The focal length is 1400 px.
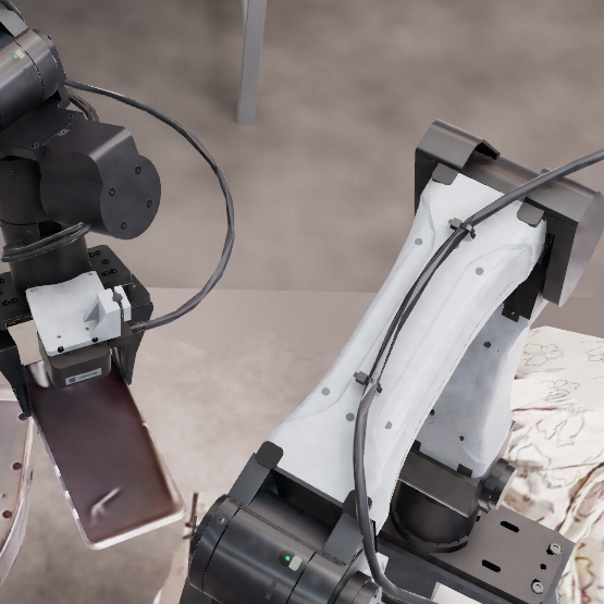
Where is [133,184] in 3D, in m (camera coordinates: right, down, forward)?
(-0.110, -0.077, 0.911)

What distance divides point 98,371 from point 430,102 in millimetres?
1915

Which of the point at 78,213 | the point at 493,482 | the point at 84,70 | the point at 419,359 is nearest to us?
the point at 419,359

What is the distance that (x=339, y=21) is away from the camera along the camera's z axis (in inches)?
114.41

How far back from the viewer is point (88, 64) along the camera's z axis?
8.996ft

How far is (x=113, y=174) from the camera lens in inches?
35.22

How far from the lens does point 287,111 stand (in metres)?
2.709

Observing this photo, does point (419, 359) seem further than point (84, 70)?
No

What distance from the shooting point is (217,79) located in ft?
9.020

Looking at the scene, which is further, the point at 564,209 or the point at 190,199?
the point at 190,199

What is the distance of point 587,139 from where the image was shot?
2740mm

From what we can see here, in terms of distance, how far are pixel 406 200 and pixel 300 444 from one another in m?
1.947

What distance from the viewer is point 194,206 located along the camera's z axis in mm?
2520

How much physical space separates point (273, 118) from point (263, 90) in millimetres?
80

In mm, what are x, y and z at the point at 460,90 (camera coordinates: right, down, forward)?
(315, -419, 2799)

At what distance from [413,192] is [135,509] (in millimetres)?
1674

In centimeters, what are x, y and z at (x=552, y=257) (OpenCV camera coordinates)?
(13.0, -2.3, 74.0)

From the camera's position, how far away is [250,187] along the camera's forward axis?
256.4cm

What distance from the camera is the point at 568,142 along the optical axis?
2.731 m

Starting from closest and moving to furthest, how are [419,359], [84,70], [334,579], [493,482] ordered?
[334,579], [419,359], [493,482], [84,70]

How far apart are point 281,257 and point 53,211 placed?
5.056 feet

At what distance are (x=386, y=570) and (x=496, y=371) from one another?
1.102 ft

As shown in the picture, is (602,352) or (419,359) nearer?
(419,359)
